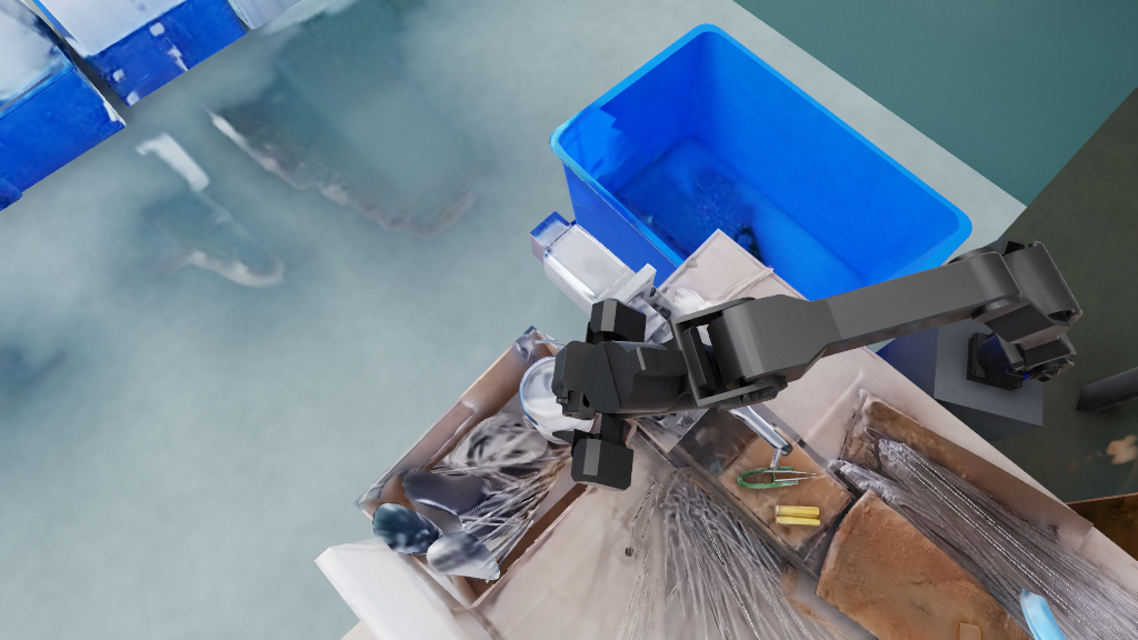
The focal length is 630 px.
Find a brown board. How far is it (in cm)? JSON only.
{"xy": [874, 552], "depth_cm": 71.7}
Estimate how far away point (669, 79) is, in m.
1.277
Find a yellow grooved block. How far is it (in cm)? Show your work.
Location: (806, 513)
Endpoints: (774, 515), (817, 515)
Size in the image = 817 − 774 = 43 px
Real size ≈ 5.0 cm
Distance from the camera = focal length × real size / size in the image = 630 × 5.0 / 43 = 73.3 cm
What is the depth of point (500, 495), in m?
0.735
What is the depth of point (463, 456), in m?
0.768
